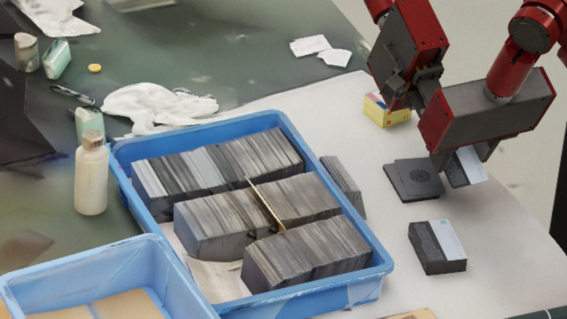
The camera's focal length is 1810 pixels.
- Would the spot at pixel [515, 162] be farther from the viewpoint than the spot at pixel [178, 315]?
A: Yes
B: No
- A
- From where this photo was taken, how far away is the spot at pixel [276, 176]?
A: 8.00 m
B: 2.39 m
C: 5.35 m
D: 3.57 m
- B
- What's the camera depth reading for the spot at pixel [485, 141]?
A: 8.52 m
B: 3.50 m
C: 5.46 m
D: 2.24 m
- D
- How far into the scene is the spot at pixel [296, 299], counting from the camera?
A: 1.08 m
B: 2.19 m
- B
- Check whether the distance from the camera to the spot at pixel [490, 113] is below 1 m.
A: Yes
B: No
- B
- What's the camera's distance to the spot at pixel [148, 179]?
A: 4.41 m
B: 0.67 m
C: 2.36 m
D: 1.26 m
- C
